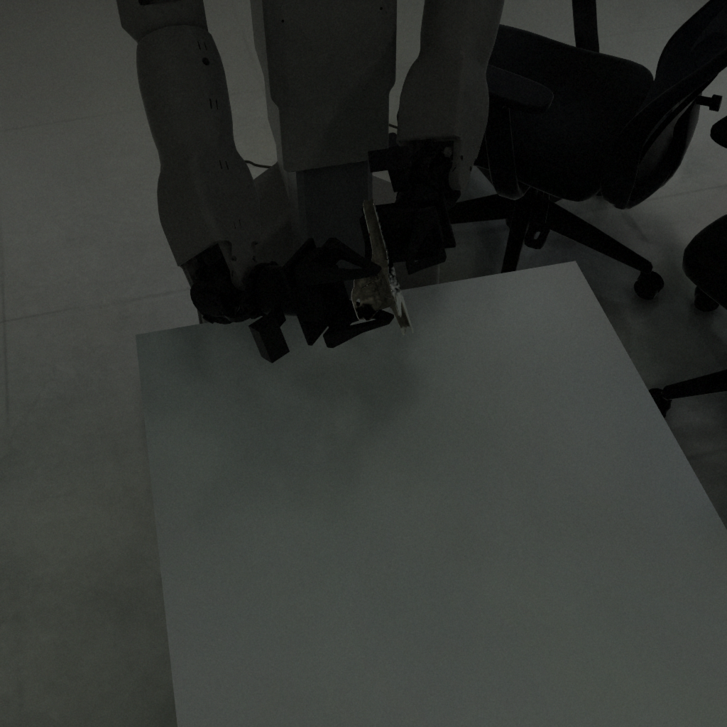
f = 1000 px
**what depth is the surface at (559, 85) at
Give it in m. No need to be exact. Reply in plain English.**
It's roughly 2.2 meters from the lens.

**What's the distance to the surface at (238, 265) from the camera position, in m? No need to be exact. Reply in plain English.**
The camera is 1.2 meters from the surface at (238, 265).

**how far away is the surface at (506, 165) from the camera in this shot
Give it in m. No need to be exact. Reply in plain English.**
That's 2.0 meters.

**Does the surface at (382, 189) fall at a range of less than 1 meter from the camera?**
No

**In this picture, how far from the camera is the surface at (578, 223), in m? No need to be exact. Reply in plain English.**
It's about 2.3 meters away.

